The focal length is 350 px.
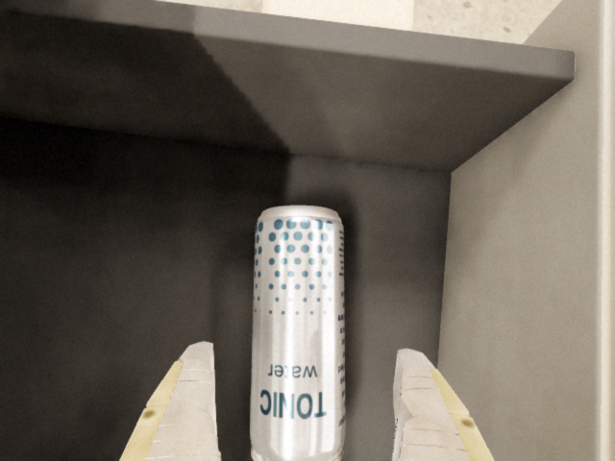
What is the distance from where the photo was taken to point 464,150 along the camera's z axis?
0.679 ft

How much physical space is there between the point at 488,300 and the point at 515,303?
23 millimetres

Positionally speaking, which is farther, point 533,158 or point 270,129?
point 270,129

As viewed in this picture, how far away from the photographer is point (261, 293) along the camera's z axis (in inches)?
7.48

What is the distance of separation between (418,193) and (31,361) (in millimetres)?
278

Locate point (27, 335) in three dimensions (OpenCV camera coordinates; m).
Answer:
(-0.182, 0.068, 0.229)

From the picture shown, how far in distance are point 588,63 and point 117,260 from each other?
267 mm

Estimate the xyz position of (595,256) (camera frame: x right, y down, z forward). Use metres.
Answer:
(0.093, 0.009, 0.114)

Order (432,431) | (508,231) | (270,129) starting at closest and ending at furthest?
(432,431)
(508,231)
(270,129)

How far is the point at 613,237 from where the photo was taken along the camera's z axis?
0.112m

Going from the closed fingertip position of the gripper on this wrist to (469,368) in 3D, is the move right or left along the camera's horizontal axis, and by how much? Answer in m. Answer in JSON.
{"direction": "right", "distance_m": 0.087}

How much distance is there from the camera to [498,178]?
0.182 m

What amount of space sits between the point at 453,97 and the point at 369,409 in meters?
0.187

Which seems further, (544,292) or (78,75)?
(78,75)

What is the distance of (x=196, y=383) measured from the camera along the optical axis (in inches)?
4.91

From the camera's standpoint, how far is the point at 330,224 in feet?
0.634

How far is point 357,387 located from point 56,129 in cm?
27.3

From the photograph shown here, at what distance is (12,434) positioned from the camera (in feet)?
0.724

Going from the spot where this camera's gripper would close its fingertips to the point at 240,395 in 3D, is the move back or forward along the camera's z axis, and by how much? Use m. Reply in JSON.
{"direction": "forward", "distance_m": 0.059}

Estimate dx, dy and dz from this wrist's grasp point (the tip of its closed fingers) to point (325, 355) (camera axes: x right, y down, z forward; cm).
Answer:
(1.0, 0.5, 1.6)

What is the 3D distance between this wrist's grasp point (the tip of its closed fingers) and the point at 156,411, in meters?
0.070

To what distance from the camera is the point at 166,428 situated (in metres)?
0.106

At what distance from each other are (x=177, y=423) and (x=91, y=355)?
0.519 feet

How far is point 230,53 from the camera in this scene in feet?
0.475

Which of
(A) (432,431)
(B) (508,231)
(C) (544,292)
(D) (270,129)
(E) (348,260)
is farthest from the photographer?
(E) (348,260)

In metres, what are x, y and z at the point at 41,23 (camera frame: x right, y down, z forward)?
(-0.107, -0.083, 0.142)
